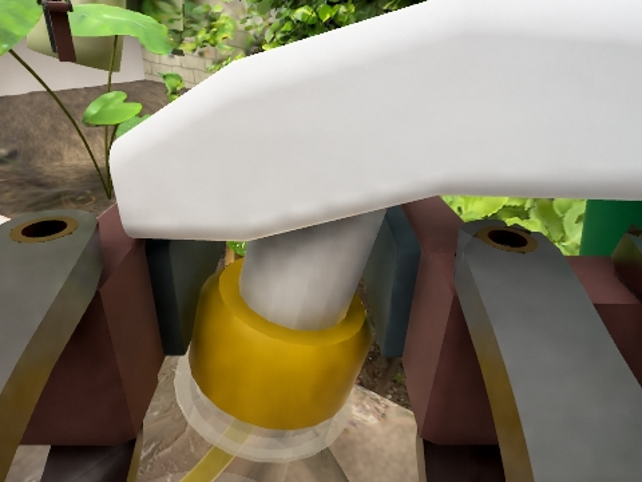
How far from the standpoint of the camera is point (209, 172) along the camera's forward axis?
44 millimetres

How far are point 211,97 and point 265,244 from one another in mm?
21

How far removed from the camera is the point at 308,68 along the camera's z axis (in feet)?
0.13

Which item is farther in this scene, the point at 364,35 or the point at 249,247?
the point at 249,247

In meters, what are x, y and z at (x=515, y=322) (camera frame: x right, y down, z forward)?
(0.015, 0.006, 0.032)

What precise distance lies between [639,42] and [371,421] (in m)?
0.50

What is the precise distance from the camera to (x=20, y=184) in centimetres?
131.3

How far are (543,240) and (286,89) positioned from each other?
0.101 ft

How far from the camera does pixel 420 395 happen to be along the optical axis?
0.174ft

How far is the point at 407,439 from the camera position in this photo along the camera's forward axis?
46.0cm

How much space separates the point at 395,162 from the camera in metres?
0.04

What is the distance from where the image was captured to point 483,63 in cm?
3.8

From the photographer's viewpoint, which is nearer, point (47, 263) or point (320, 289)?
point (47, 263)

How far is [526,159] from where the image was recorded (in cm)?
4.1

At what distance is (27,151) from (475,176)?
6.391 ft

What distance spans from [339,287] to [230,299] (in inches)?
0.64

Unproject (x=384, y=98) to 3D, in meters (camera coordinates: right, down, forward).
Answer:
(0.006, -0.014, 0.040)

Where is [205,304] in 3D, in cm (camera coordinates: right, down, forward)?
(-1.7, 0.9, 6.1)

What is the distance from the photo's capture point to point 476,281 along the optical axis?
0.04 metres

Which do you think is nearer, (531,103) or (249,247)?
(531,103)
